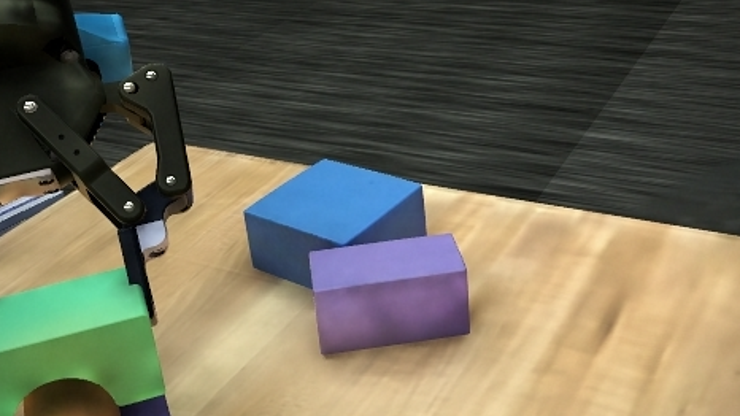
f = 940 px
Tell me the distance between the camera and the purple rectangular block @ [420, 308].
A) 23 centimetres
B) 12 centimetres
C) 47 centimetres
C) 47 centimetres
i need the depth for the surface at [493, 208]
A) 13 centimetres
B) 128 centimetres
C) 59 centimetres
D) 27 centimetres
C) 59 centimetres
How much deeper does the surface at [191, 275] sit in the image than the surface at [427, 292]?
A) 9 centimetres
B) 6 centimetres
A) 9 centimetres
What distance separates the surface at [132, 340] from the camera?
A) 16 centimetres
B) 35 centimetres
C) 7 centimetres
B) 35 centimetres
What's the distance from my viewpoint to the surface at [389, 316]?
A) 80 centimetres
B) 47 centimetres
B) 47 centimetres
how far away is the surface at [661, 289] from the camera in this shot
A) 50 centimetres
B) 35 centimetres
A) 50 centimetres
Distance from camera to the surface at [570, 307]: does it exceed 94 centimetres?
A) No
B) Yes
A) No
